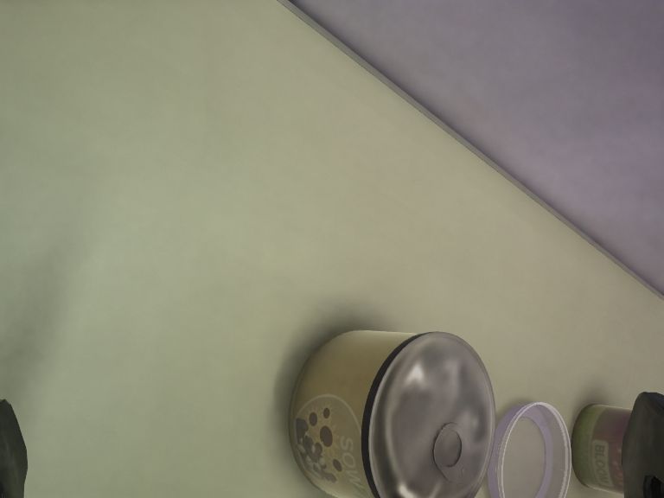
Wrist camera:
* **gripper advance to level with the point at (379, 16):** 22 centimeters
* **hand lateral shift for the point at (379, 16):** 3 centimeters right
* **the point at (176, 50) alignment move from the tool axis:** 6 centimeters left, 2 centimeters up
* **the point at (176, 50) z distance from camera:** 25 centimeters
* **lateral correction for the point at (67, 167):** left
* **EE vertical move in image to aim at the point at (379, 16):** up
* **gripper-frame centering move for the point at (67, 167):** 9 centimeters left, 1 centimeter down
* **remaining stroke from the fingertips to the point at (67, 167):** 13 centimeters
